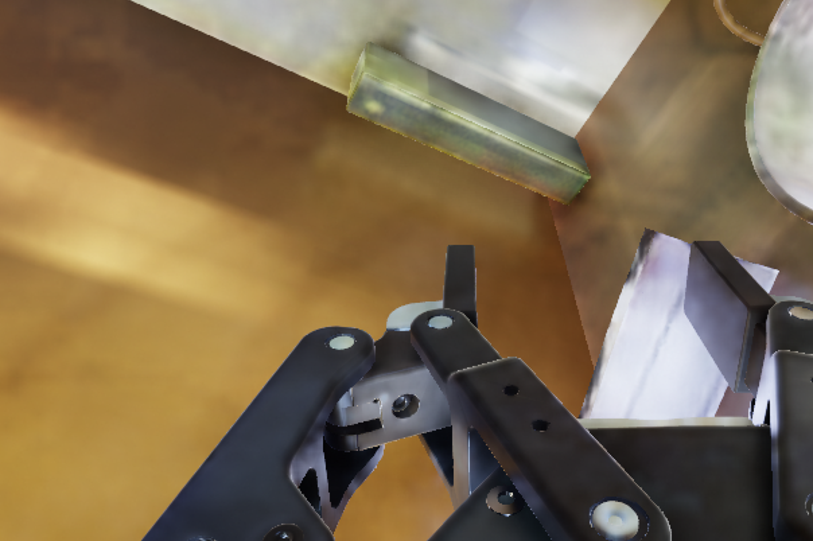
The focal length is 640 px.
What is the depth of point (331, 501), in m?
0.112
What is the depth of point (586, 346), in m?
0.282
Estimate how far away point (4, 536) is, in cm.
13.2
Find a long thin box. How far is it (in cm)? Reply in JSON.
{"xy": [545, 159], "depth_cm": 32.0}
